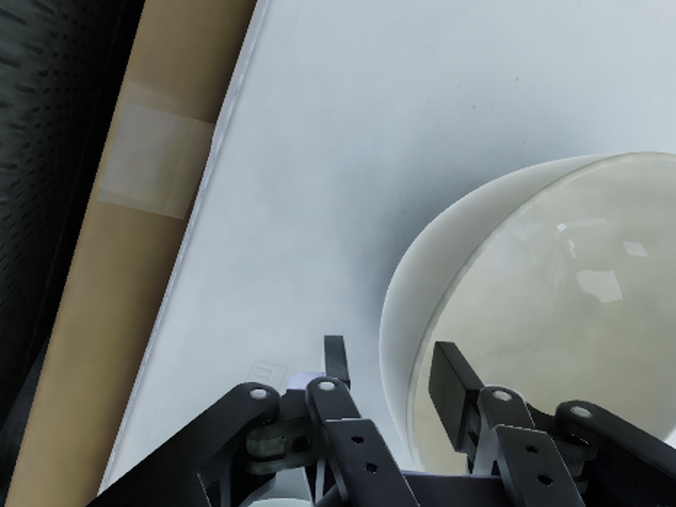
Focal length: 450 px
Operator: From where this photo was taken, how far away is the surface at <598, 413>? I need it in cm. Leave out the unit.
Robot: 12.0
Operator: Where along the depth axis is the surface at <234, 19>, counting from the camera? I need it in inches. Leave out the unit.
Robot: 7.9
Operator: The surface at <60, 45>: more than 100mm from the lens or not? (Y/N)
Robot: Y
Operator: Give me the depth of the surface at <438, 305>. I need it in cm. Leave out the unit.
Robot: 13.8
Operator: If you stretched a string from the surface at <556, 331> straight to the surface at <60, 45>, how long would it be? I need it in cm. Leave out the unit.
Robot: 28.8
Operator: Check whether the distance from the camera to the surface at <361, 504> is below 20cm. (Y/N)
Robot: Y
